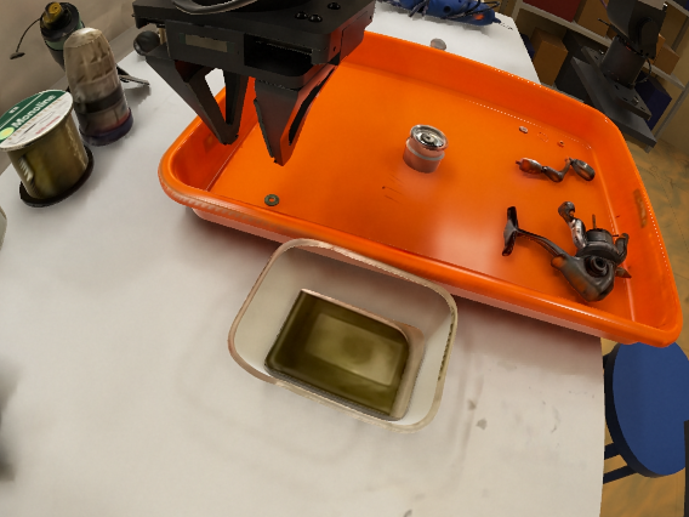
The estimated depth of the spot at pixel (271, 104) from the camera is 0.159 m.
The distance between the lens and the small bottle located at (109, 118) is 0.282 m.
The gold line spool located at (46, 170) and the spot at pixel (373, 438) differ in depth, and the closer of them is the spot at pixel (373, 438).
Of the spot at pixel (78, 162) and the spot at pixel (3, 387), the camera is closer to the spot at pixel (3, 387).
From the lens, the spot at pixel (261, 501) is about 0.171 m away.
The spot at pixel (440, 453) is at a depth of 0.199 m.
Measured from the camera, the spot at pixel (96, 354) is 0.198 m away.
